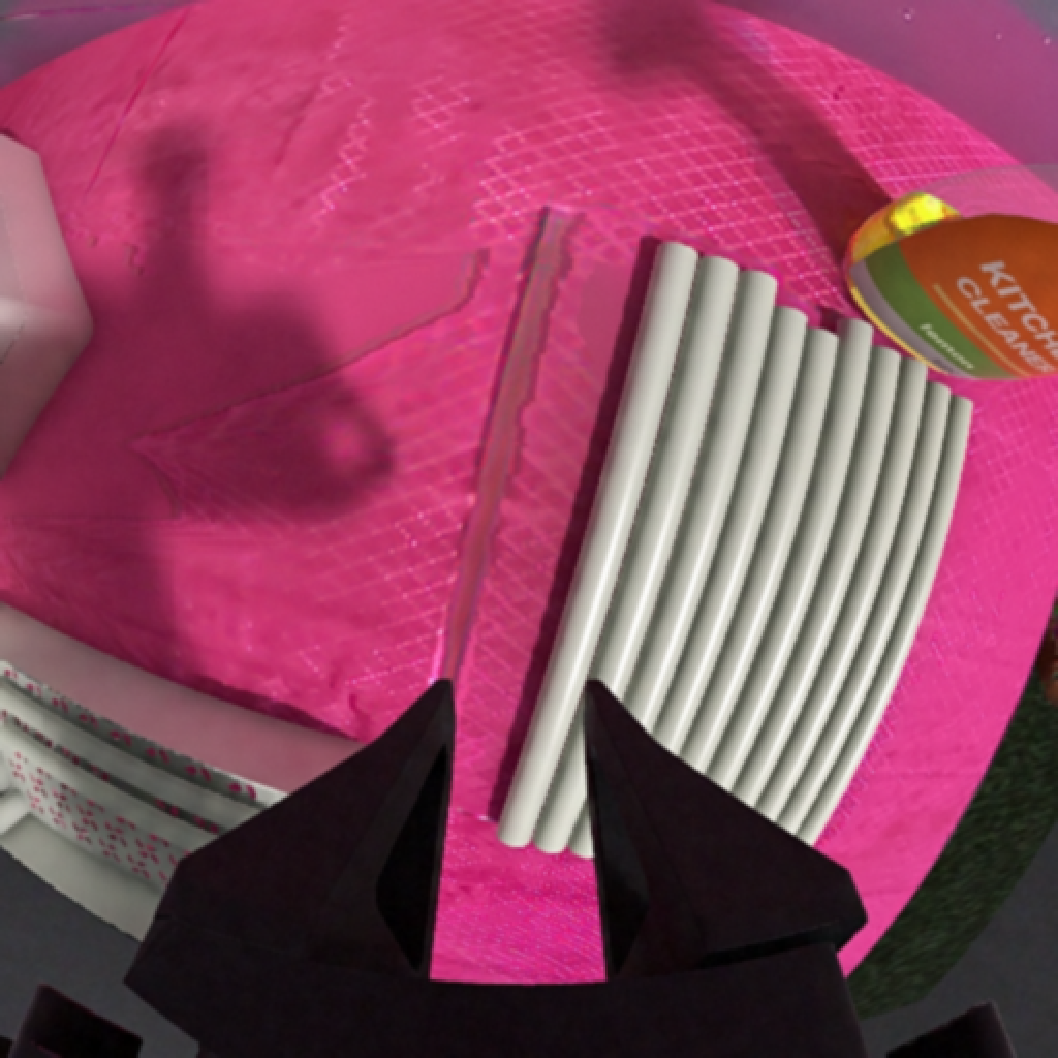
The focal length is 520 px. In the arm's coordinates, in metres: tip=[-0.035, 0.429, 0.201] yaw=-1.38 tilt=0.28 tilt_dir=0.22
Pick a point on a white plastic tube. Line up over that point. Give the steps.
White plastic tube: at (668, 277)
Spot straight below the gripper: (525, 584)
Gap right in the picture: about 0.057 m
Gap up in the picture: about 0.127 m
Picture right, in the arm's axes = (cos(yaw), sin(yaw)) = (cos(-1.38), sin(-1.38)) = (0.190, -0.982)
Picture up, in the arm's axes = (-sin(yaw), cos(yaw)) = (0.982, 0.190)
Move = gap right * picture right + gap up * picture up = 0.057 * (0.190, -0.982) + 0.127 * (0.982, 0.190) = (0.136, -0.032) m
Goal = tip + move = (-0.035, 0.429) + (0.136, -0.032) = (0.101, 0.397) m
Length of the move = sqrt(0.136^2 + (-0.032)^2) = 0.140 m
Already lined up (within 0.02 m)? 0.140 >= 0.02, so no
